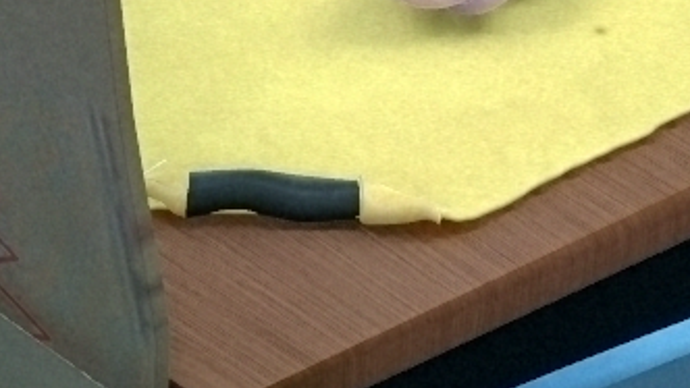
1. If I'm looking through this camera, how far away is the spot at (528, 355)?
1.99 m
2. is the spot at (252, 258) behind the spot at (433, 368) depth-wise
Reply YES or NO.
NO
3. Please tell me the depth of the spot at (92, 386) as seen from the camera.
1.12 m
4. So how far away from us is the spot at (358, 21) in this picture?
1.26 m
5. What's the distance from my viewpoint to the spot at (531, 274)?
1.16 m
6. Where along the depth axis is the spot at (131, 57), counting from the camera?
1.24 m
